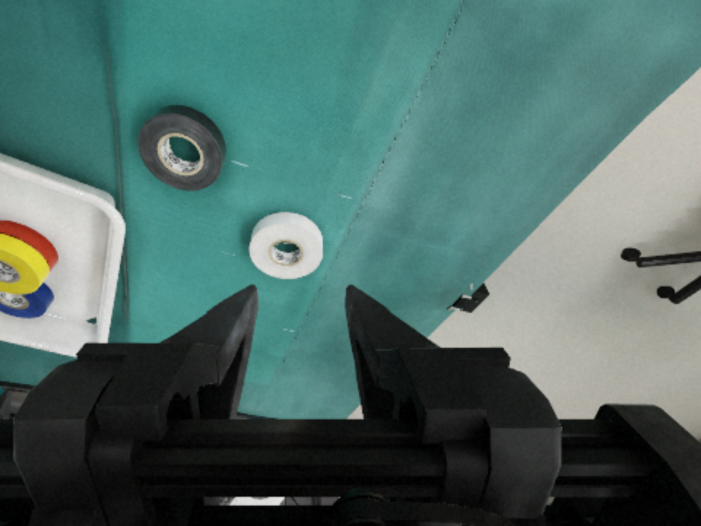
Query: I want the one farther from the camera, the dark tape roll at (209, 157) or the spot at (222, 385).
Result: the dark tape roll at (209, 157)
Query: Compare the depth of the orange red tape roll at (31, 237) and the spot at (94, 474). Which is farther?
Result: the orange red tape roll at (31, 237)
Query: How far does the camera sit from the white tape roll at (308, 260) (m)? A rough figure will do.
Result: 0.36 meters
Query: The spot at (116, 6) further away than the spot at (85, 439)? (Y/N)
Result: Y
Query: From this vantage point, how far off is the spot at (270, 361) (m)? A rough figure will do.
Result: 0.53 meters
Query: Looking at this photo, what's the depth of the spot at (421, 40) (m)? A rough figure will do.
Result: 0.25 meters
